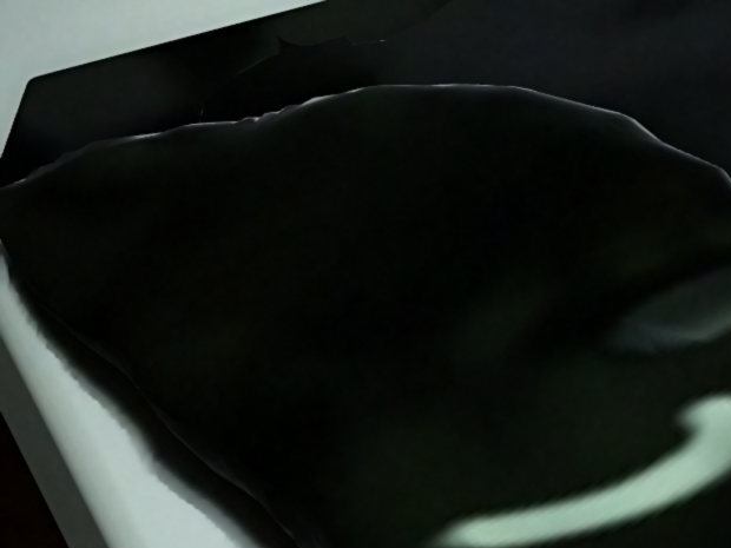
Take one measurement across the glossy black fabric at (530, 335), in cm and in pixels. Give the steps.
Physical size ~ 7.2 cm
Endpoints: (296, 543), (720, 168)
Apparent size = sqrt((720 - 296)**2 + (543 - 168)**2) = 566 px
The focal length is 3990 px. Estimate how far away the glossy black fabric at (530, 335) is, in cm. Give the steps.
Distance from the camera = focal length * physical size / apparent size = 3990 * 7.2 / 566 = 50.8 cm
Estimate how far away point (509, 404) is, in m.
0.496
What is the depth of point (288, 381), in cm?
50.4
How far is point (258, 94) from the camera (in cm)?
55.6
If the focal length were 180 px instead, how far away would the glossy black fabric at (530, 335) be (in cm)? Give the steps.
Distance from the camera = focal length * physical size / apparent size = 180 * 7.2 / 566 = 2.3 cm
